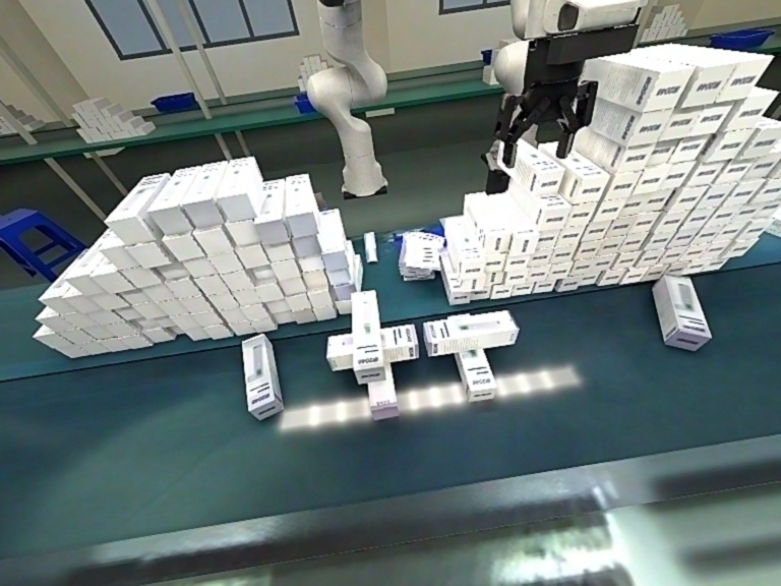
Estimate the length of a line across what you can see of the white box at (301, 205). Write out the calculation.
True size ≈ 5.4 cm
Edges: (285, 208), (315, 203)
Apparent size = √((315 − 285)² + (208 − 203)²) = 30 px
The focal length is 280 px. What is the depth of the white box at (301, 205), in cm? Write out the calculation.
Distance = focal length × true size ÷ apparent size = 280 × 5.4 ÷ 30 = 50.4 cm
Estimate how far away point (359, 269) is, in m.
0.760
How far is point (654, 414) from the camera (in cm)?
48.9
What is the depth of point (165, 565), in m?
0.406
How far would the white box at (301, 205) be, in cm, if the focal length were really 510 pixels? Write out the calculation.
Distance = focal length × true size ÷ apparent size = 510 × 5.4 ÷ 30 = 91.8 cm
